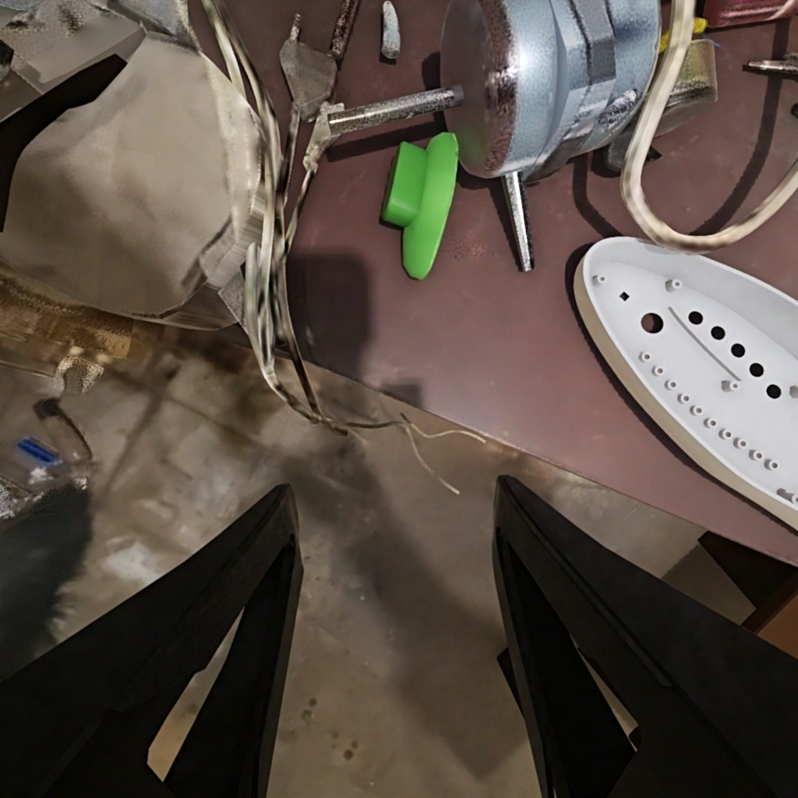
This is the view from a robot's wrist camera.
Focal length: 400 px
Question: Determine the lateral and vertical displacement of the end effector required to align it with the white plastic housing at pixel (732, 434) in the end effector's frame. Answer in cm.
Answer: Right by 18.5 cm, down by 5.4 cm

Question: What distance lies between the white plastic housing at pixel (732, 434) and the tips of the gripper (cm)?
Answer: Roughly 21.7 cm

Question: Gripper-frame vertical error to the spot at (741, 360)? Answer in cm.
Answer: Down by 2.3 cm

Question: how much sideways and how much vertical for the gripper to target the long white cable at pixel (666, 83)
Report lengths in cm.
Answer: Right by 12.1 cm, up by 10.2 cm

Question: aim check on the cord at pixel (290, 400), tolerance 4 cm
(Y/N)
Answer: N

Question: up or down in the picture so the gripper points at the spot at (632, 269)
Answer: Up

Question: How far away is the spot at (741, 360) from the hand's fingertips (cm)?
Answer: Roughly 23.5 cm

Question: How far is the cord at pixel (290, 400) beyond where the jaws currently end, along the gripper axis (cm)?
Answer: Roughly 13.6 cm

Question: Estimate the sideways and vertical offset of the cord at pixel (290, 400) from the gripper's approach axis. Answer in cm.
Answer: Left by 5.9 cm, down by 5.0 cm

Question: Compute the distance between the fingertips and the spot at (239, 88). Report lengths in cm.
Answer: Roughly 24.9 cm

